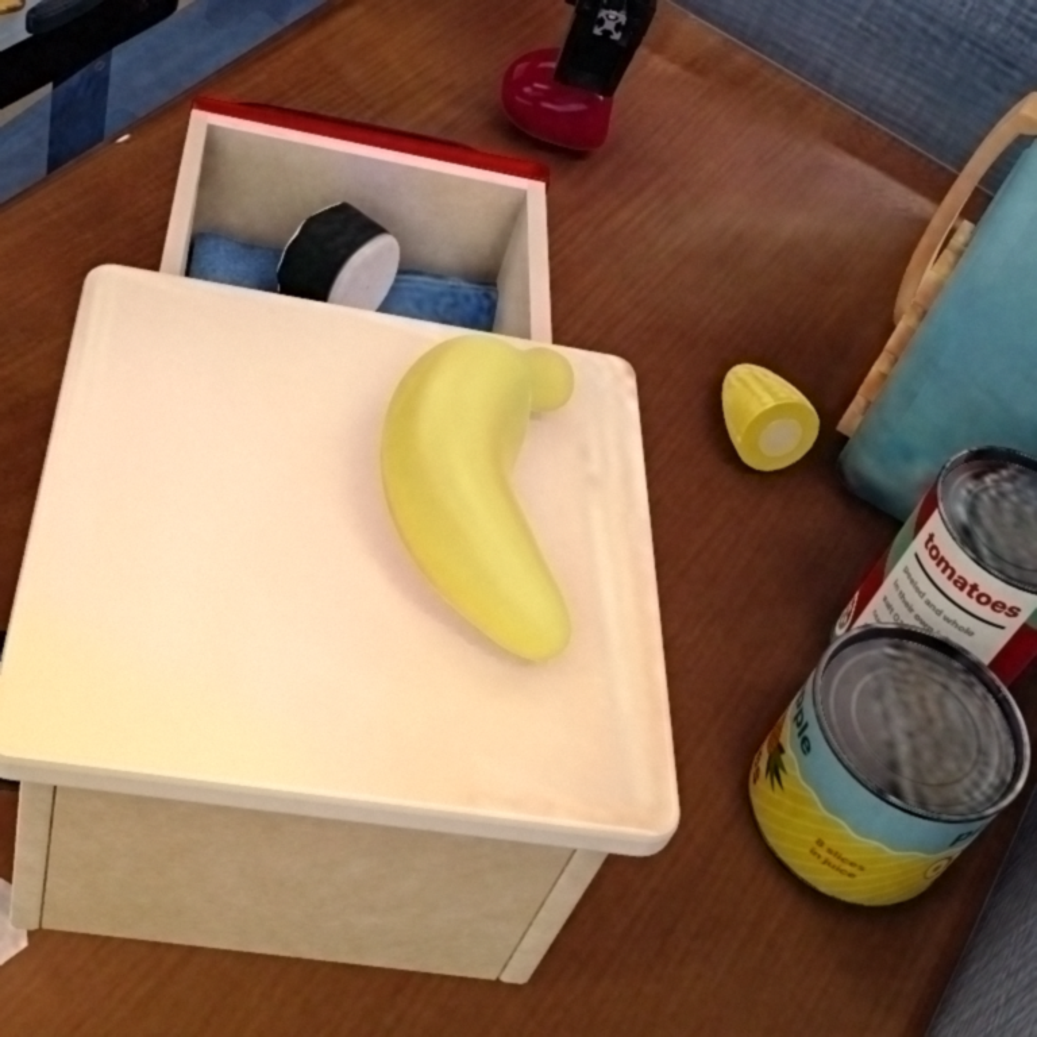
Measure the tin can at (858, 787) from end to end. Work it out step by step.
True span ≈ 8.4 cm
Opposite edges: (783, 867), (980, 660)
Span in pixels = √((980 − 783)² + (867 − 660)²) = 286 px
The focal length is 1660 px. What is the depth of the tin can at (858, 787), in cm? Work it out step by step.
Depth = focal length × true span ÷ span in pixels = 1660 × 8.4 ÷ 286 = 48.8 cm
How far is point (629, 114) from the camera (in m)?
0.713
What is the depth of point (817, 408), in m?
0.625
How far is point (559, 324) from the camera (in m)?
0.616
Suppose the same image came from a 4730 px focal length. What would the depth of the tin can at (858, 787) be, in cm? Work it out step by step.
Depth = focal length × true span ÷ span in pixels = 4730 × 8.4 ÷ 286 = 138.9 cm
